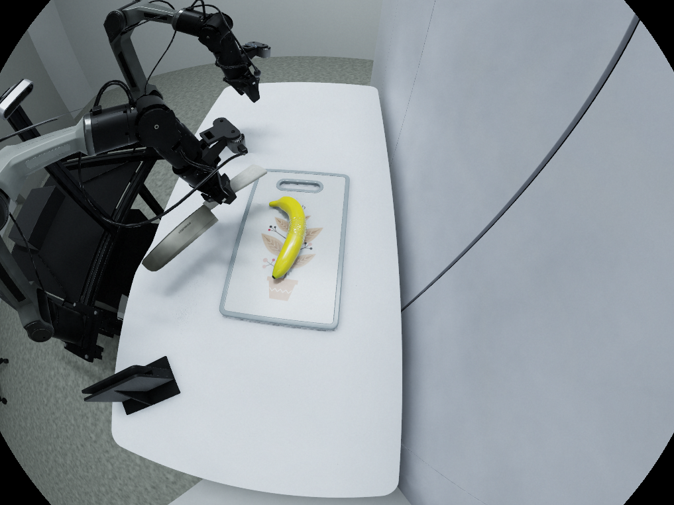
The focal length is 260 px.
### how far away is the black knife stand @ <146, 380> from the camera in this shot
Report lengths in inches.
Around 12.8 in

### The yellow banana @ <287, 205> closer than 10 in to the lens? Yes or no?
No

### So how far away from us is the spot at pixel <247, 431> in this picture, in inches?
Around 14.6 in

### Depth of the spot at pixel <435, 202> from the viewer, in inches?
Around 16.0 in

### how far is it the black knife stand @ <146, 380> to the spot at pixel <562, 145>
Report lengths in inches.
Around 23.8 in

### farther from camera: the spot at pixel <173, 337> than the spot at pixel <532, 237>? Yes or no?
Yes

